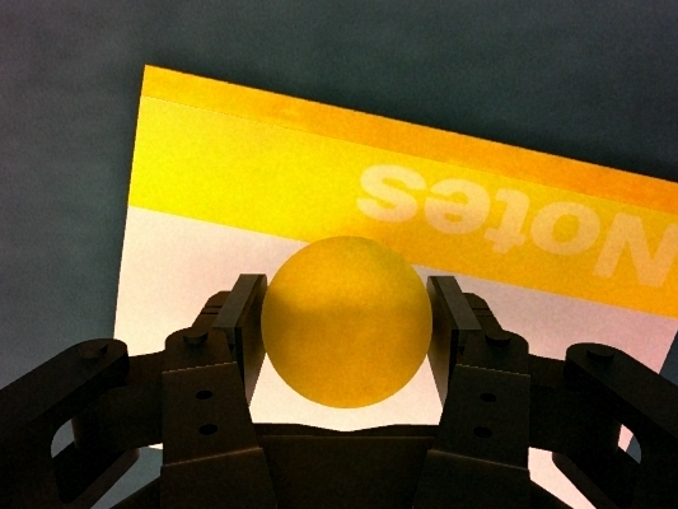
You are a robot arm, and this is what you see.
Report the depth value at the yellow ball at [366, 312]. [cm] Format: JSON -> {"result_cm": 13.1}
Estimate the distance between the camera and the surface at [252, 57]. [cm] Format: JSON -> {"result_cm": 19.0}
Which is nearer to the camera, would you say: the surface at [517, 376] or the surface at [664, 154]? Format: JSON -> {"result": "surface at [517, 376]"}
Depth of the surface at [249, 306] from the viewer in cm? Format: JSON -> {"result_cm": 13.3}
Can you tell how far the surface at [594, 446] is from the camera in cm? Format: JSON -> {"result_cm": 10.7}
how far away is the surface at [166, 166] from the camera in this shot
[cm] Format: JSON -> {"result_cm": 19.6}
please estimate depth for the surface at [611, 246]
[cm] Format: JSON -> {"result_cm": 20.3}
